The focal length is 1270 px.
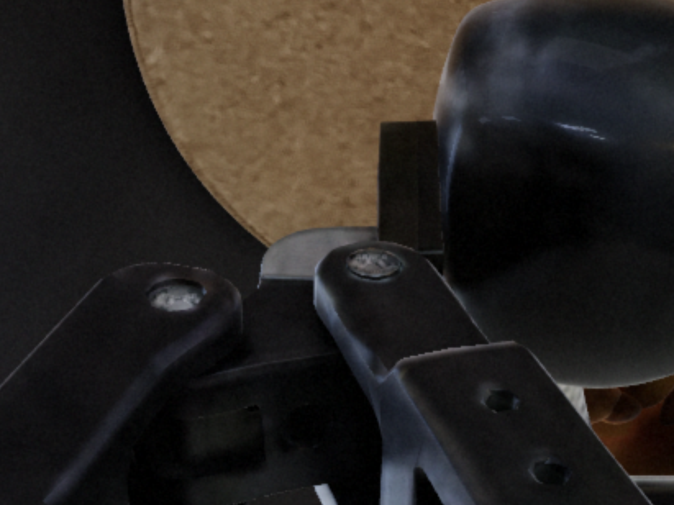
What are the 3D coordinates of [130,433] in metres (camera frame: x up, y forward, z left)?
(-0.014, 0.103, 0.016)

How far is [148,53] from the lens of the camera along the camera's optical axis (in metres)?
0.295

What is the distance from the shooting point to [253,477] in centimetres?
12.2

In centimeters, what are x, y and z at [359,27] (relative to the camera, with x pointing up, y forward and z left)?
(5.1, 29.1, -0.5)

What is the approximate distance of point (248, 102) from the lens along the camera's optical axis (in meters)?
0.300

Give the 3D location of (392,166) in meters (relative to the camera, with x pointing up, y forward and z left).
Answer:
(0.010, 0.149, -0.007)

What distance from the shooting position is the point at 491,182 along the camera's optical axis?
147mm

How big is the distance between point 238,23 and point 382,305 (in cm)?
18.6

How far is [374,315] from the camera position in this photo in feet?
0.374

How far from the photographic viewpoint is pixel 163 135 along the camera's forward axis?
1.034ft

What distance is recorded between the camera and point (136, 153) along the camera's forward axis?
1.041 ft

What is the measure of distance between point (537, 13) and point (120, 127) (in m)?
0.173

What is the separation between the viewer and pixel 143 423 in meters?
0.106

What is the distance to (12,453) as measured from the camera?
97mm
